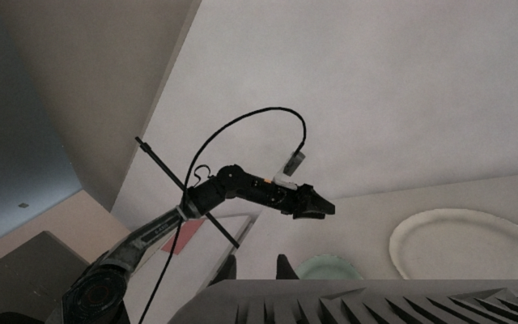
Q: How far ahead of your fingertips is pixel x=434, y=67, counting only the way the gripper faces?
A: About 0.230 m.
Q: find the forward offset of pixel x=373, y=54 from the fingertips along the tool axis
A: Around 0.269 m to go.
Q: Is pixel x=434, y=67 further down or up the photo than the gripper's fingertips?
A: In the photo, pixel x=434, y=67 appears further up.
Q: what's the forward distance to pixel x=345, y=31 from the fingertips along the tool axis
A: 0.279 m or so.
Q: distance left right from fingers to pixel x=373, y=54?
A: Looks like 0.228 m to the right.
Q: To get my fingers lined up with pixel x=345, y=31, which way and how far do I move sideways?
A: That's 0.173 m to the right.
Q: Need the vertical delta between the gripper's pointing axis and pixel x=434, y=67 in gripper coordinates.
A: Looks like 0.211 m up.
